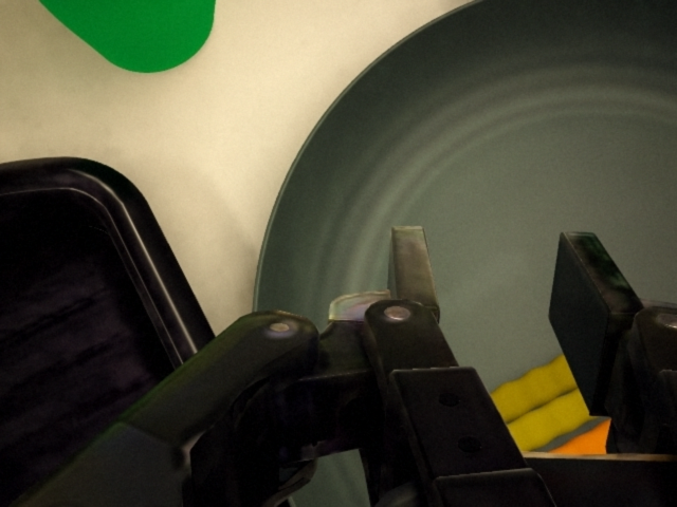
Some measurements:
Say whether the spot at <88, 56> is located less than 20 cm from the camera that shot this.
no
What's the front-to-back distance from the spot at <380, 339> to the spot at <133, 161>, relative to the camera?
Around 19.2 cm, I think.
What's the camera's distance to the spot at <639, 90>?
It's about 30.7 cm away.
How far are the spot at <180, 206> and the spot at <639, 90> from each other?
About 17.9 cm apart.
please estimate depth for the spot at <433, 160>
Around 30.1 cm.
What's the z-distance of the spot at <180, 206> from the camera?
It's roughly 30.6 cm from the lens.
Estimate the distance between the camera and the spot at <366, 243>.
29.1 cm, roughly.
